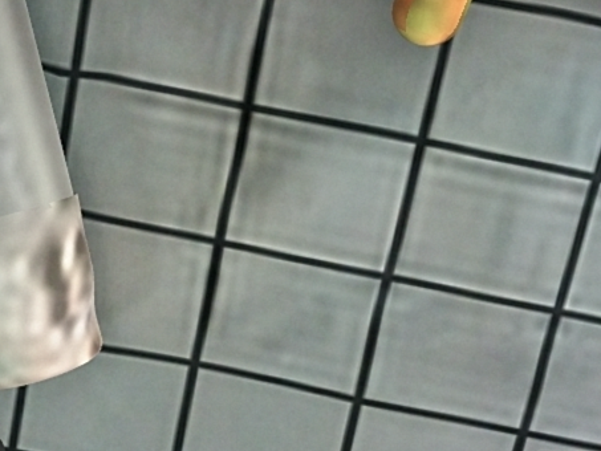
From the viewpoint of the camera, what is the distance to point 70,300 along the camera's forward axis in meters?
0.221

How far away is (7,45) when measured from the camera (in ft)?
0.693

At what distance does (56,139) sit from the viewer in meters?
0.225

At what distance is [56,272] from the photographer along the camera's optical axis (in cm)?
21.7

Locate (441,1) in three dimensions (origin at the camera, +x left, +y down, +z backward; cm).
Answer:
(-3.1, -5.0, -20.8)

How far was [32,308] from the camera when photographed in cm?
21.4

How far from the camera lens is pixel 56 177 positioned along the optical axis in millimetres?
221

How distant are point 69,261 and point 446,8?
10.7cm

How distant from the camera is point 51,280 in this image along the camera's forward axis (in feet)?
0.710

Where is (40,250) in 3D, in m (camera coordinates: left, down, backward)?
(0.062, 0.006, -0.215)

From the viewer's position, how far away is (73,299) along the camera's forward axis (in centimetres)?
22.2

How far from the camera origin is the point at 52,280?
0.217 metres

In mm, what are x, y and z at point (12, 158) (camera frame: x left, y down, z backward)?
(67, -16, -210)
